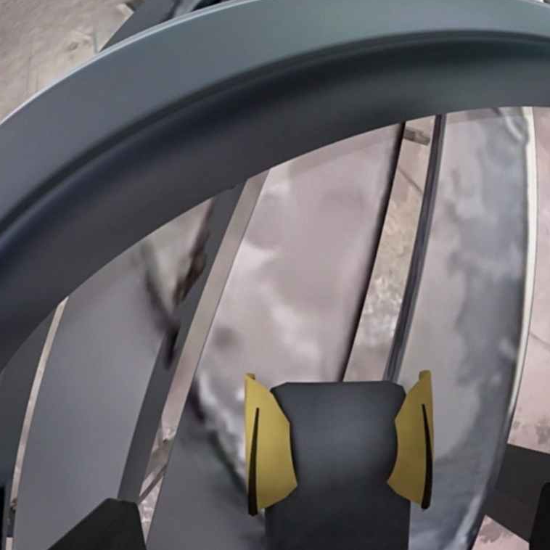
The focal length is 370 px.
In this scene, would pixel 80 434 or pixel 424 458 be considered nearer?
pixel 424 458

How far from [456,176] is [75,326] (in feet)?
0.584

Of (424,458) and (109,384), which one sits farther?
(109,384)

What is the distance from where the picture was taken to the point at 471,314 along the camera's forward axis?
129 millimetres

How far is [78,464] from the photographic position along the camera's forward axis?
0.124 m

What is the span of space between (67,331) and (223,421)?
0.077 metres

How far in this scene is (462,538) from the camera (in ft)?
0.342

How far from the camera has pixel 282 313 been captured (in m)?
0.136

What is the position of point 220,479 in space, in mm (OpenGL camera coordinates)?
(-21, -75, -120)

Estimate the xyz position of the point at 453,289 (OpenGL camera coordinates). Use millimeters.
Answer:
(70, -6, -132)

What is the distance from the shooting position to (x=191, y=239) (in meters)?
0.147

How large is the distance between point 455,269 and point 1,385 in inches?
8.30

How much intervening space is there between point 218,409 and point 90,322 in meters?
0.065

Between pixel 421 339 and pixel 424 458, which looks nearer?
pixel 424 458

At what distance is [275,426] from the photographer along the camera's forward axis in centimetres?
10.5

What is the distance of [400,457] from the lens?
3.76 inches

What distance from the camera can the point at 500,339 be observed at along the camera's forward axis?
12.5 centimetres
